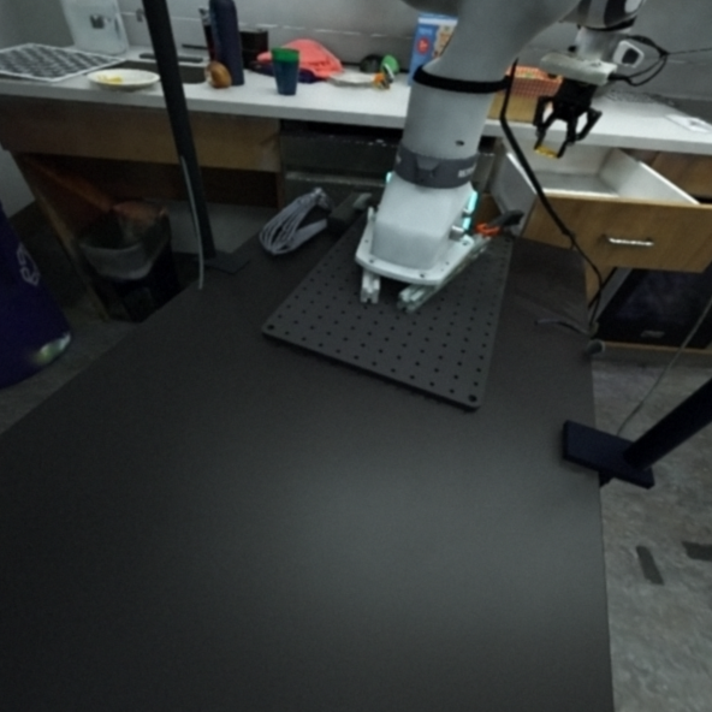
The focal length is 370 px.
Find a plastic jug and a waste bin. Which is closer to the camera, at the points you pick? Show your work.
Plastic jug: pixel (88, 3), depth ≈ 116.4 cm
Waste bin: pixel (118, 256), depth ≈ 134.3 cm
Depths: 116.4 < 134.3
Answer: plastic jug
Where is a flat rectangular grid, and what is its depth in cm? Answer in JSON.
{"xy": [47, 69], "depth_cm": 105.0}
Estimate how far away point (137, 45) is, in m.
1.38
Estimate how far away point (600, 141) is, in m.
0.99
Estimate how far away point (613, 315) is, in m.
1.40
